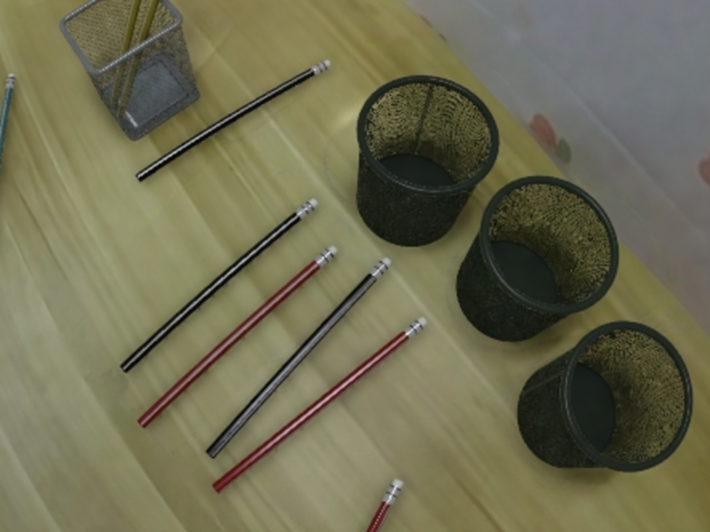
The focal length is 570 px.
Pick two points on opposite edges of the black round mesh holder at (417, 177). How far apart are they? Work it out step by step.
Actual span ≈ 8.3 cm
Edges: (359, 161), (495, 161)
Span in the image = 495 - 359 = 136 px
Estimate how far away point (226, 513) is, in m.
0.35
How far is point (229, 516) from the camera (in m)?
0.35
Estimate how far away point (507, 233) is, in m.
0.43
